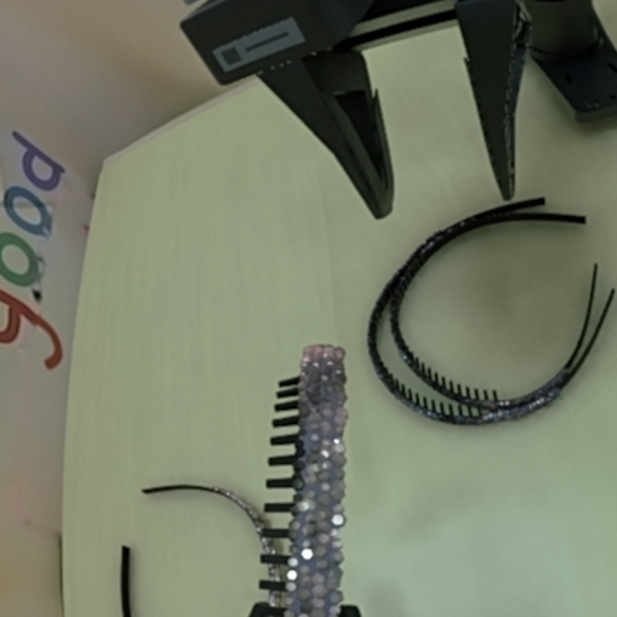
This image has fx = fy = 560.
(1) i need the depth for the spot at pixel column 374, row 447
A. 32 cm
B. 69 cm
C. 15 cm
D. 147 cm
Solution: A. 32 cm
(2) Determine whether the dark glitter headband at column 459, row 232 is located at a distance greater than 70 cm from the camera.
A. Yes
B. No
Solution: B. No
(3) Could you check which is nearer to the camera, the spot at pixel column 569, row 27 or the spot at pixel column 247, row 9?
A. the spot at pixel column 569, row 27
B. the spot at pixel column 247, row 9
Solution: B. the spot at pixel column 247, row 9
